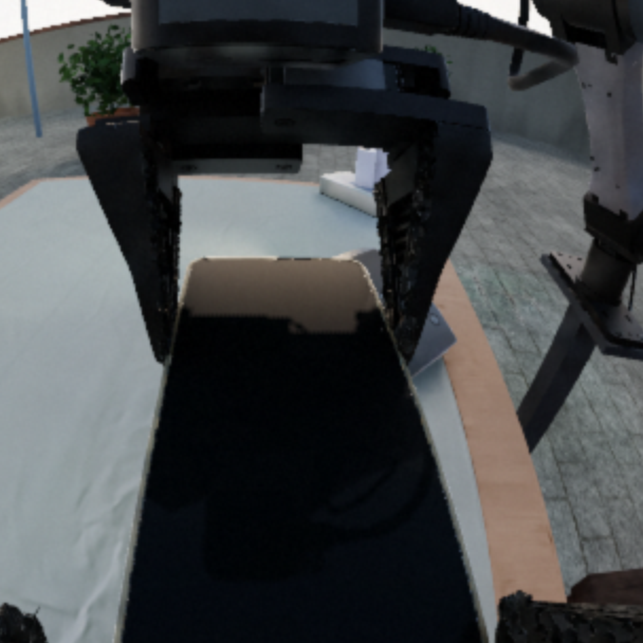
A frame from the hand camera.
Which is at a greater distance from the camera, the white box at (341, 193) or the black phone at (246, 468)?
The white box
Which is at a greater distance from the camera, point (282, 127) or point (187, 470)?
Point (282, 127)
Which is at a greater distance from the camera, point (140, 593) or point (419, 455)?
Point (419, 455)
Which is at a greater distance from the camera, point (30, 536) or point (608, 428)?
Point (608, 428)
Calculate the distance from the black phone at (246, 468) to the white box at (341, 193). Answer in inches.
23.5 inches
Tell me how far into the scene point (233, 449) sits, measured from the camera. Answer in inches.
4.3 inches
If you measured straight from point (608, 428) to point (187, 470) with a ruler, what would you get (inches)?
51.5 inches
how far point (419, 455) from point (140, 593)
Answer in inches.
3.0 inches
